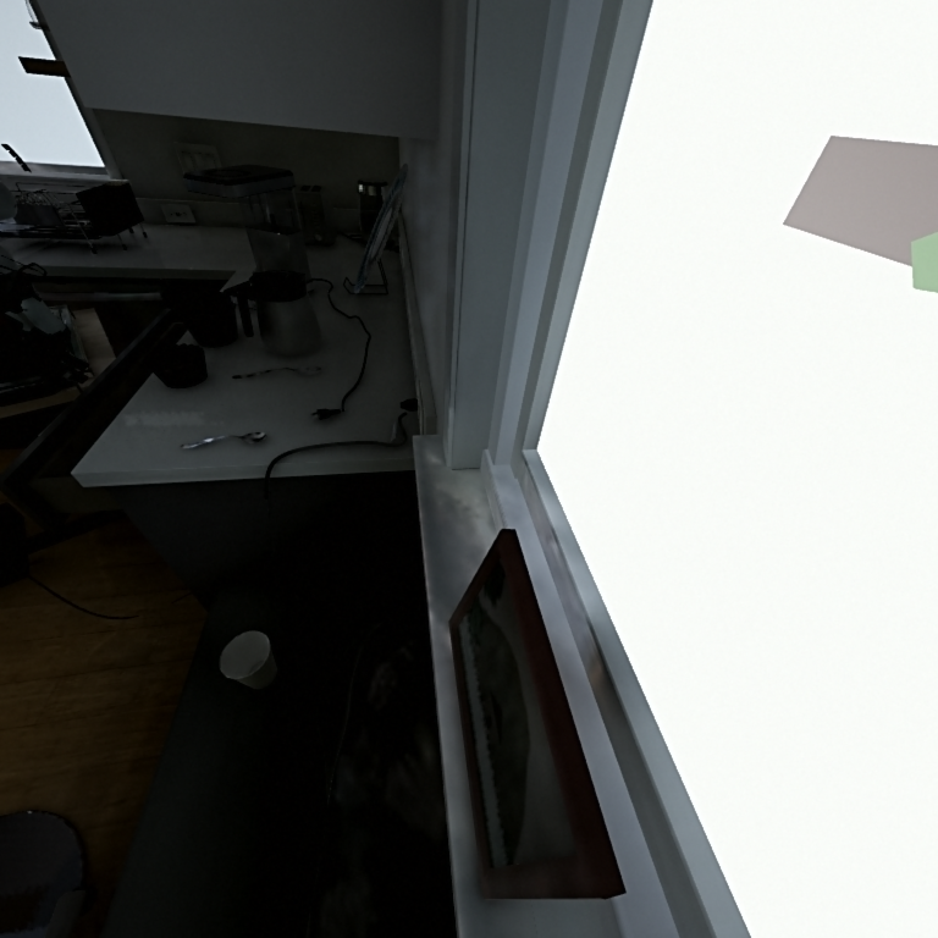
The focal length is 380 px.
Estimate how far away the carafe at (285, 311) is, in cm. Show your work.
Real size ≈ 17.7 cm
Endpoints: (242, 322), (312, 305)
Apparent size = √((312 - 242)² + (322 - 305)²) = 72 px
Distance from the camera = focal length × real size / apparent size = 380 × 17.7 / 72 = 93.4 cm
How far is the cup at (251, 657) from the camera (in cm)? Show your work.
Real size ≈ 11.9 cm
Endpoints: (224, 646), (277, 669)
Apparent size = √((277 - 224)² + (669 - 646)²) = 58 px
Distance from the camera = focal length × real size / apparent size = 380 × 11.9 / 58 = 78.0 cm
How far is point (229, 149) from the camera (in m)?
1.712
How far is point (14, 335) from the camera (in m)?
0.758
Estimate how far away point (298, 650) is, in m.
0.862
